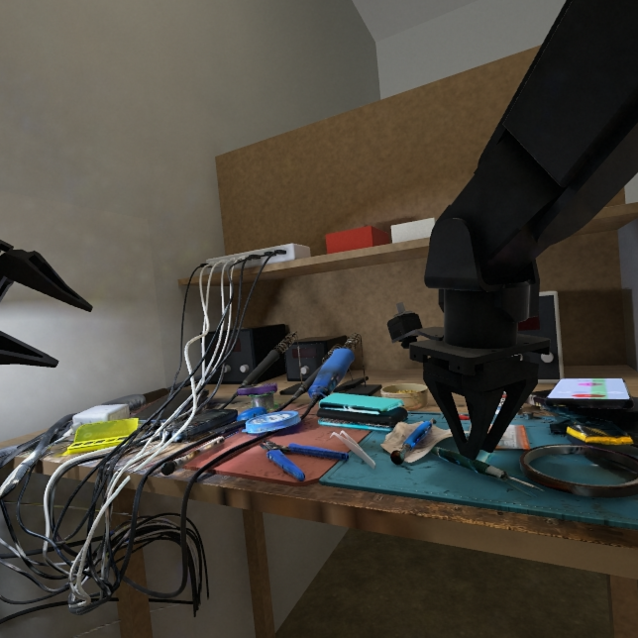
Prompt: Estimate the distance from the camera to the green screwdriver at (468,465). Answer in millimetres. Leave out the unit.
Response: 342

Prompt: How far away from the viewer does the smartphone at (616,388) sit (millimetres)? Leave out the unit.
Response: 429

Prompt: Looking at this photo, what's the depth of the white screwdriver at (170,469) (millimetres)? Leave out the unit.
Response: 393

Prompt: How much distance separates the camera from point (217,196) (millimetres)? Leave out the unit.
Response: 1120

